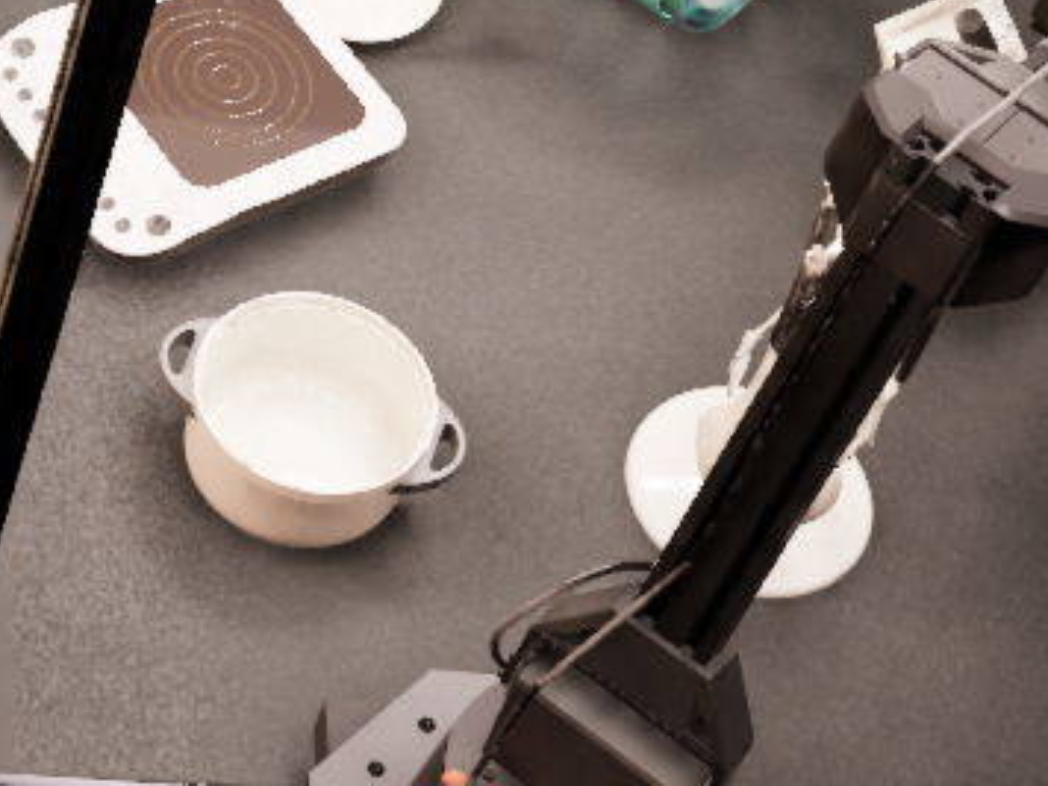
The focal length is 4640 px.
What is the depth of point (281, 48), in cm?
235.1
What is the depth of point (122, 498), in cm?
220.0
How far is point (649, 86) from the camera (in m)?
2.42
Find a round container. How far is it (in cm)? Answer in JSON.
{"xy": [342, 443], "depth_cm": 223.8}
